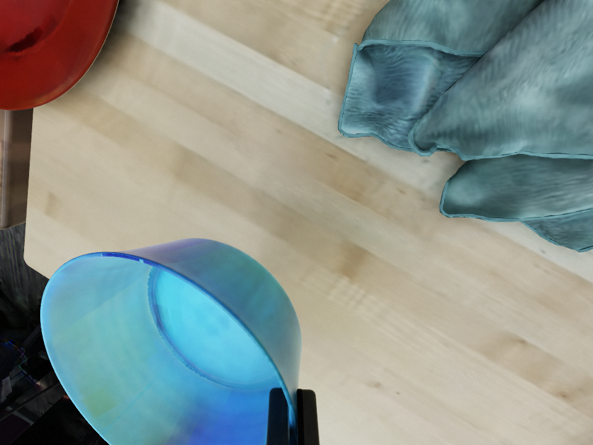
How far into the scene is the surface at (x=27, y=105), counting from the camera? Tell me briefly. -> I'd estimate 21.8cm.
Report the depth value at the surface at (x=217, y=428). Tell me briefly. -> Roughly 16.0cm from the viewpoint.
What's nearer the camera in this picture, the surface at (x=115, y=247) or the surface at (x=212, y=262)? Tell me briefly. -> That's the surface at (x=212, y=262).
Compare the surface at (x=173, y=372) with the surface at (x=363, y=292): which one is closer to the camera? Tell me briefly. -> The surface at (x=173, y=372) is the nearer one.
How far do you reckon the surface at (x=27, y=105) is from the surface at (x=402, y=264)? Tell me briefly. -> Around 28.5cm, point to point.
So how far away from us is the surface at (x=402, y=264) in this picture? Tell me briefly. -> It's about 21.5cm away.
